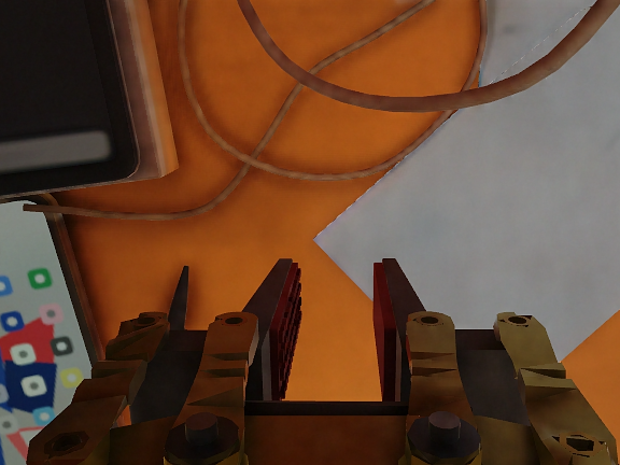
sensor-to-small black dropper nozzle at x=180, y=294 distance: 26.5 cm
larger camera distance the spot at pixel x=267, y=430 or the thin brownish cable at x=306, y=174: the thin brownish cable at x=306, y=174
the spot at pixel x=473, y=68 range from camera: 25.4 cm
the spot at pixel x=384, y=447 depth estimate: 8.4 cm
the small black dropper nozzle at x=180, y=294–the thin brownish cable at x=306, y=174 distance: 8.4 cm
